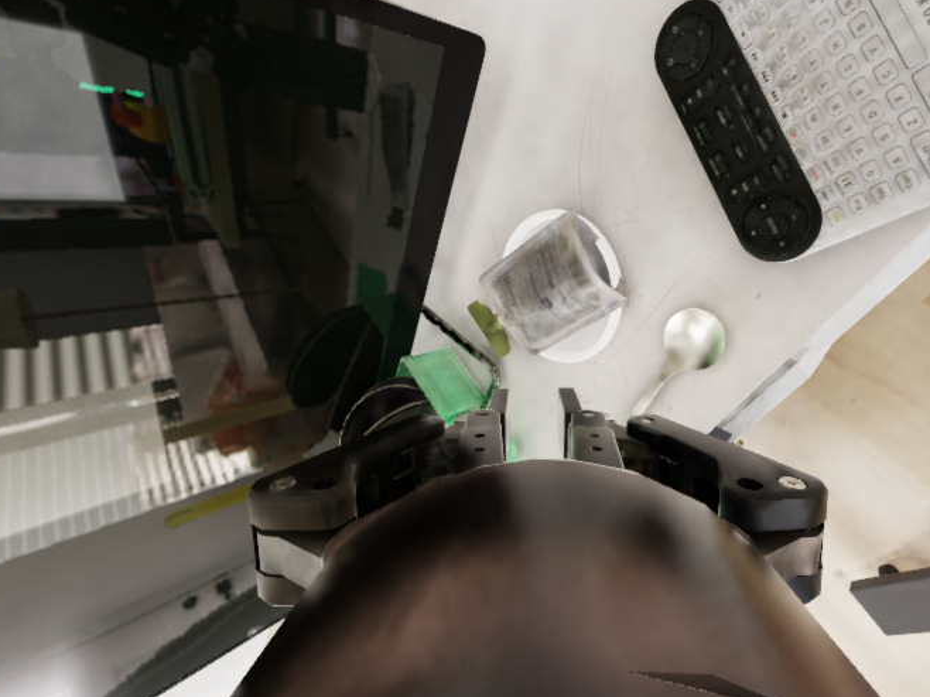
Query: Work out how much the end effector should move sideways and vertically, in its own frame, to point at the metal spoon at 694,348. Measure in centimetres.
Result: right 10.2 centimetres and up 1.7 centimetres
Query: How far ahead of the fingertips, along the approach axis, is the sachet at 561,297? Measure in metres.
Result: roughly 0.098 metres
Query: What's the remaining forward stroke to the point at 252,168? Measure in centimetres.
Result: roughly 6.1 centimetres
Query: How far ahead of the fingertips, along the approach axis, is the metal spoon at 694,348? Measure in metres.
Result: roughly 0.070 metres
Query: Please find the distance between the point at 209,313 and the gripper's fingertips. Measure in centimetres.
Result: roughly 23.8 centimetres
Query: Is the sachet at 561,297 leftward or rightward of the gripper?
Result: right
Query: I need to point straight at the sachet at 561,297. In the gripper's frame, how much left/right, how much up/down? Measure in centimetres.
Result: right 2.1 centimetres and up 4.7 centimetres
